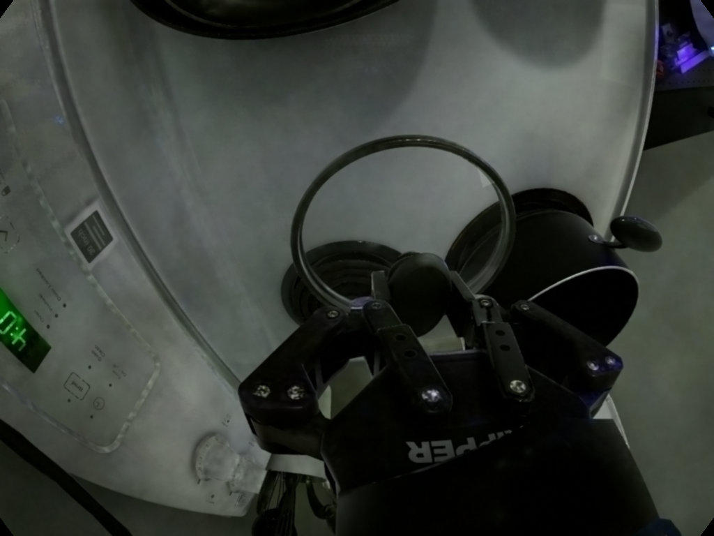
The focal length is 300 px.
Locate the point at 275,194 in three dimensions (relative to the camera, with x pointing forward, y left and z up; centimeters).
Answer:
(29.4, 8.4, 7.5)

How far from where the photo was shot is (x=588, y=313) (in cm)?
33.8

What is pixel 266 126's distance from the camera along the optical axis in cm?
24.7

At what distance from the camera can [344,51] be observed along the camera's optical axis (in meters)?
0.204

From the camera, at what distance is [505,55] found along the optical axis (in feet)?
0.648

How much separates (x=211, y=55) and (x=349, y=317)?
0.829 ft

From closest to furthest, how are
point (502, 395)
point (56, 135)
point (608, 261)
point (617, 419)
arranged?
point (502, 395)
point (56, 135)
point (608, 261)
point (617, 419)

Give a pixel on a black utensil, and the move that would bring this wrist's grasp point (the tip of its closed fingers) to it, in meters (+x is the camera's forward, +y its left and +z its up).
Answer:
(318, 512), offset (0.228, 0.099, -0.416)

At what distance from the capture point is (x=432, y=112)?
0.785 feet

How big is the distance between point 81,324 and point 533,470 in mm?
228

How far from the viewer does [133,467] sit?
0.155 meters

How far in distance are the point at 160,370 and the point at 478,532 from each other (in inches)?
9.85

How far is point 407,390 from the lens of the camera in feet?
0.247

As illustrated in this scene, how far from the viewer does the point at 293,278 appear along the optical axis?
1.198 ft

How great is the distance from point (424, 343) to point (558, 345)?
0.379 metres

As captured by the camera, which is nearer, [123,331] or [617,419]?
[123,331]

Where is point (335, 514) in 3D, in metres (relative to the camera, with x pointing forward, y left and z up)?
(0.399, 0.038, -0.428)

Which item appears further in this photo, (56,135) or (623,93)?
(623,93)
